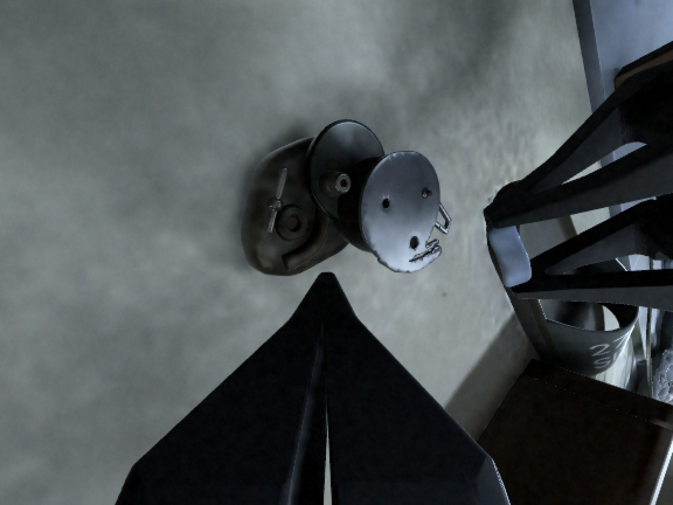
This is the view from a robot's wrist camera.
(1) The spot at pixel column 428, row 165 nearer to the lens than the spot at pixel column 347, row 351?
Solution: no
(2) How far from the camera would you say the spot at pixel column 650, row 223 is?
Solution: roughly 13.9 centimeters
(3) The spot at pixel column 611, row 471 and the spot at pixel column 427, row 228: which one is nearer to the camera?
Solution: the spot at pixel column 427, row 228
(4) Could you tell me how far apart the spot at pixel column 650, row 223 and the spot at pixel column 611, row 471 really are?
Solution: roughly 20.4 centimeters
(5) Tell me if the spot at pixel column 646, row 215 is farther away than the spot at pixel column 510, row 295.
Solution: no
